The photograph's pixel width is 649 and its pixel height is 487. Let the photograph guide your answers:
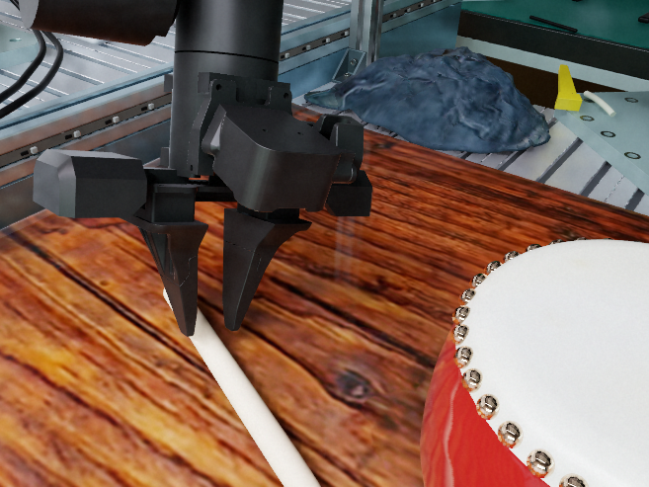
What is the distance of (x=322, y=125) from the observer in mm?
328

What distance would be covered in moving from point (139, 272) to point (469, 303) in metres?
0.273

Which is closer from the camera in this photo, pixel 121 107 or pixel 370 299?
pixel 370 299

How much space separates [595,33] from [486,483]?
1.033 metres

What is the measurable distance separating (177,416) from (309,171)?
0.157 meters

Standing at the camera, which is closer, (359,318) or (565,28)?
(359,318)

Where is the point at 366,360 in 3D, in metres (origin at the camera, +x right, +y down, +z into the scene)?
(0.026, 0.071, 0.397)

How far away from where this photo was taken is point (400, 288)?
0.458m

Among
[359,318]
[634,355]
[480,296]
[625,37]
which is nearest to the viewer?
[634,355]

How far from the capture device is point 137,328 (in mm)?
411

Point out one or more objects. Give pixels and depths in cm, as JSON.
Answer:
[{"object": "wooden drumstick", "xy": [250, 406], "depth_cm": 33.9}]

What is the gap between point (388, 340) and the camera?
412 mm

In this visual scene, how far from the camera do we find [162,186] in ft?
1.062

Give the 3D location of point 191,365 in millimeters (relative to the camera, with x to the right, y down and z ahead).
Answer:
(-80, 73, 386)

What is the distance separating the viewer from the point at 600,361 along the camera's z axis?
0.753 feet

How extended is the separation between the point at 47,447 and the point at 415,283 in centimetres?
25.8

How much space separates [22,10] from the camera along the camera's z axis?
30.7cm

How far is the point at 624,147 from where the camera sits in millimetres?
641
